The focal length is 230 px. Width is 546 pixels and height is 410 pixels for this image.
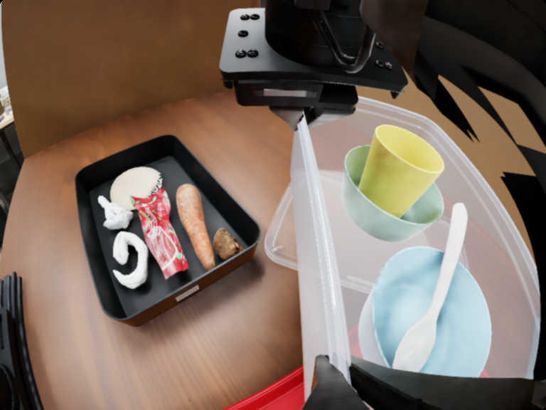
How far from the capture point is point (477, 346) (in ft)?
0.356

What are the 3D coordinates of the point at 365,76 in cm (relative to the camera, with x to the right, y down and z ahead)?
(4.7, -6.6, 10.1)

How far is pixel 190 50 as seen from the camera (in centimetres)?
49.3

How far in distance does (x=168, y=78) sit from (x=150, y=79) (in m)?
0.051

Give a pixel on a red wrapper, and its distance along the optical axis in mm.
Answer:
(171, 253), 237 mm

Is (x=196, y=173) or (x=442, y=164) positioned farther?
(x=196, y=173)

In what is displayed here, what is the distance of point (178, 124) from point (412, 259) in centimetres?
50.7

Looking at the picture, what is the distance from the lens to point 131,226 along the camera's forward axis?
0.898ft

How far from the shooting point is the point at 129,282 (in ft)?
0.675

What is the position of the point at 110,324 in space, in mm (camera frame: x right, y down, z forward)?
(-174, 128, 185)

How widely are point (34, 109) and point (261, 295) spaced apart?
64.2cm

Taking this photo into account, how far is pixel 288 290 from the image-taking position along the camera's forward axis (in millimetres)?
248

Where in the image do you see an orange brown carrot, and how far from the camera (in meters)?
[205,248], 0.245 meters

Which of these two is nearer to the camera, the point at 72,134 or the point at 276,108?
the point at 276,108

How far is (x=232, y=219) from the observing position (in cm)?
28.9

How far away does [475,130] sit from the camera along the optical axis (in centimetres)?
31.5

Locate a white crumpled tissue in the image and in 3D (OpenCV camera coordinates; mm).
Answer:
[117, 218], at (-202, 18, 257)

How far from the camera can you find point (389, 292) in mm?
177

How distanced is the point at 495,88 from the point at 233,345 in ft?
0.803

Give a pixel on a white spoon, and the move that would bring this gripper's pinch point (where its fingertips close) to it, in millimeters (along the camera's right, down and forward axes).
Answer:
(425, 333), offset (95, 33, 57)

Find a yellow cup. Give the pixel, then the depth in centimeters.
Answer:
[402,178], 17.6 centimeters

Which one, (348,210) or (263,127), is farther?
(263,127)
